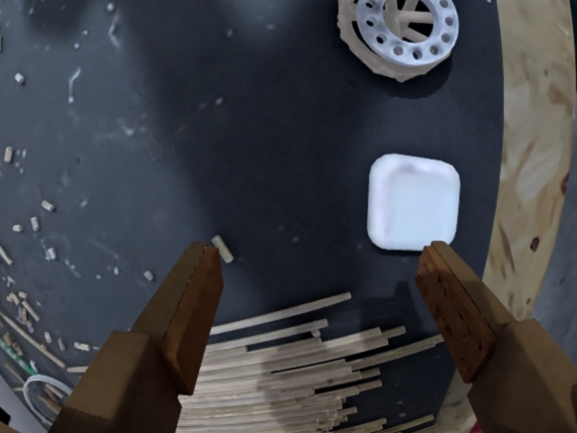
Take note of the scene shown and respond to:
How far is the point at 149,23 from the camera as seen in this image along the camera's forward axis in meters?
0.12

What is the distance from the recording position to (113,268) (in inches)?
6.72

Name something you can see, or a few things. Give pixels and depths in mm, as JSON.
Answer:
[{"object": "small white box", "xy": [418, 189], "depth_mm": 128}, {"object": "stick wheel", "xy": [359, 50], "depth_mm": 112}, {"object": "wooden stick", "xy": [416, 348], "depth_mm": 172}, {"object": "white ring", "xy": [34, 406], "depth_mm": 231}]

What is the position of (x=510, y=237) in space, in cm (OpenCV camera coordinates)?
(13.5, 1.2, 15.3)

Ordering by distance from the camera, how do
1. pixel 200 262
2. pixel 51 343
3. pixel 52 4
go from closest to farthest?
pixel 200 262 → pixel 52 4 → pixel 51 343

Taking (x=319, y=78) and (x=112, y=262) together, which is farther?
(x=112, y=262)

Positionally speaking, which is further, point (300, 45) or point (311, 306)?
point (311, 306)

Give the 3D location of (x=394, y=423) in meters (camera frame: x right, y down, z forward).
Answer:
(0.094, 0.183, 0.218)

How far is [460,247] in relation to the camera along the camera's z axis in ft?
0.51

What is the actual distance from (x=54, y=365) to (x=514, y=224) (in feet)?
1.33

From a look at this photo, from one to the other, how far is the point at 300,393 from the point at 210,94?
191 millimetres

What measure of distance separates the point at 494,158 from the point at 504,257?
6.6cm

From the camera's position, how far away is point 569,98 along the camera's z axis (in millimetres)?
119

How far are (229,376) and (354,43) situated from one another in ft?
0.69

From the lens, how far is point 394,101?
13.0 centimetres

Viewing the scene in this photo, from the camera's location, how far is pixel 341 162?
142 mm

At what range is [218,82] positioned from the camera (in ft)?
0.43

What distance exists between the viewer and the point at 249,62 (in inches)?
5.02
